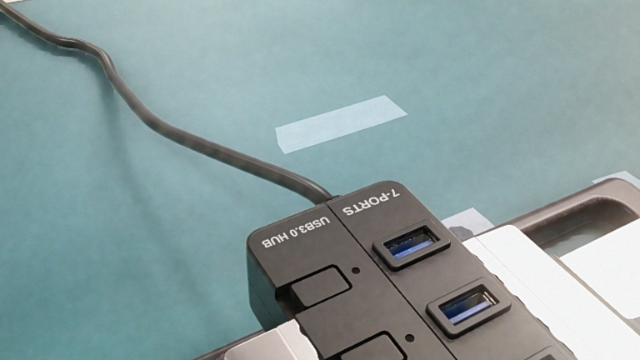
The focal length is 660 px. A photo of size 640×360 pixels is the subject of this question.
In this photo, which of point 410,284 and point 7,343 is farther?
point 7,343

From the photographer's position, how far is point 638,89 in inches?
12.88

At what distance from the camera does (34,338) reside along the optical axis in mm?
199

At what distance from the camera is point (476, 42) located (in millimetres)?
356

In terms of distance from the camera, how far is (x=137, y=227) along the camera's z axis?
237 millimetres

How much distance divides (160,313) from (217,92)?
12.8 cm

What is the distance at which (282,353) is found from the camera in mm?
134

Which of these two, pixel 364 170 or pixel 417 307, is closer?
pixel 417 307

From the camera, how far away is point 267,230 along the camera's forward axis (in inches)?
6.26

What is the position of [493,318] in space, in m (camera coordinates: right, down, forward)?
(0.037, 0.030, 0.141)

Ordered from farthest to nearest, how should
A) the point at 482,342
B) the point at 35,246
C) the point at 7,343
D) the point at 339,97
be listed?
the point at 339,97 > the point at 35,246 > the point at 7,343 > the point at 482,342

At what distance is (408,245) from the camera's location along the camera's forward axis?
160 mm

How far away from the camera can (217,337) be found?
0.203 metres

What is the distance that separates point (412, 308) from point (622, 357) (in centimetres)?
4.4

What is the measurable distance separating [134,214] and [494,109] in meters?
0.169

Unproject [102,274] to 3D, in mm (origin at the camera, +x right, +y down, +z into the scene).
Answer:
(-72, 32, 220)

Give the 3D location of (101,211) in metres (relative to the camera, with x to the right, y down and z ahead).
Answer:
(-0.080, 0.012, 0.242)

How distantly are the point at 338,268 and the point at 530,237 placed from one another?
0.352ft

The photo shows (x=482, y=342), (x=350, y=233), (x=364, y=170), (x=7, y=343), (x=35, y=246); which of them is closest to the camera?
(x=482, y=342)

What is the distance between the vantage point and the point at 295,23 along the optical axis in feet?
1.186

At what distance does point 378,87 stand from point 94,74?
0.135 m

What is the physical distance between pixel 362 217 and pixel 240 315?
0.068 meters

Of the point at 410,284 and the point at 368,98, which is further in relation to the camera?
the point at 368,98
